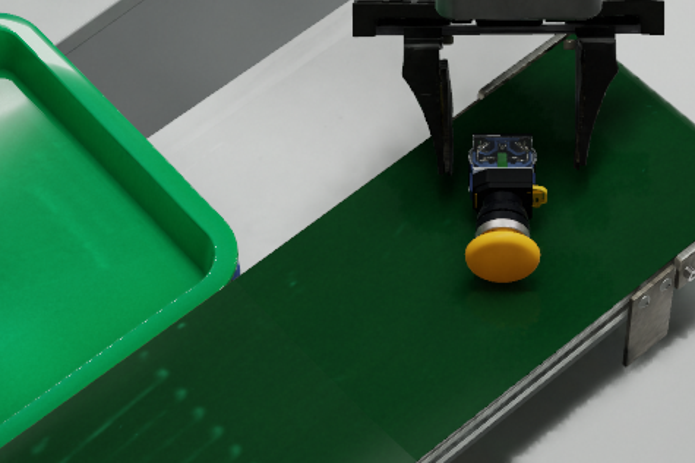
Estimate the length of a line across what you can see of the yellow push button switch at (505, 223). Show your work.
Physical size: about 8.1 cm
Endpoints: (504, 282), (509, 133)
Size in the image = sqrt((509 - 504)^2 + (282 - 133)^2) = 149 px
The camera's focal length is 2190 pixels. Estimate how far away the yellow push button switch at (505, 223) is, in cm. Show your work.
Depth = focal length * physical size / size in the image = 2190 * 8.1 / 149 = 119.1 cm
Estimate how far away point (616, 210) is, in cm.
115.1
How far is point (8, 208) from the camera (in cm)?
122.3
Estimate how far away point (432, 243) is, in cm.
114.4
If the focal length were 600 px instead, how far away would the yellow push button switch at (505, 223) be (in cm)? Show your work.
Depth = focal length * physical size / size in the image = 600 * 8.1 / 149 = 32.6 cm
